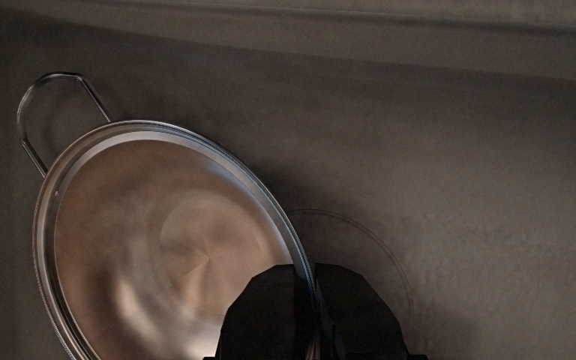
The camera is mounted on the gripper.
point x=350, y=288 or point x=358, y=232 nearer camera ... point x=350, y=288
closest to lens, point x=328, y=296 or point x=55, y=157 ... point x=328, y=296
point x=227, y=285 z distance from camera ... 178 millimeters
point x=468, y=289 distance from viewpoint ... 148 millimeters
